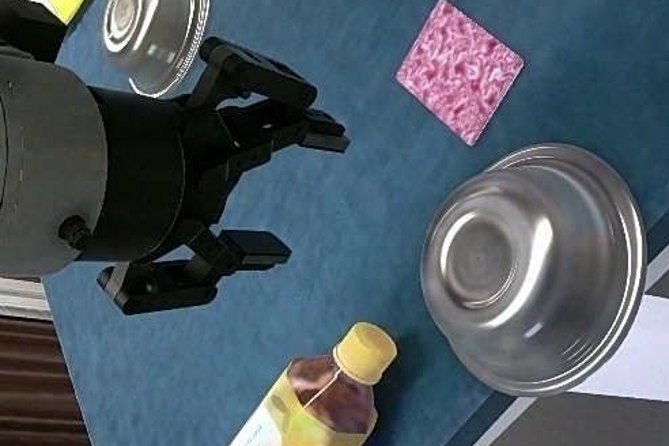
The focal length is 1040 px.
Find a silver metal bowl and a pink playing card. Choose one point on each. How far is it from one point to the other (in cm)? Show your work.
Silver metal bowl: at (509, 238), depth: about 52.0 cm
Pink playing card: at (472, 82), depth: about 60.9 cm
Offset across the image: about 9.3 cm
Depth offset = 60.9 - 52.0 = 8.9 cm
Total distance = sqrt(offset across the image^2 + depth offset^2) = sqrt(9.3^2 + 8.9^2) = 12.9 cm
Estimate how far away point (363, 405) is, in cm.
61.2
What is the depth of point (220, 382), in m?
0.779
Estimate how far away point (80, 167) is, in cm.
39.1
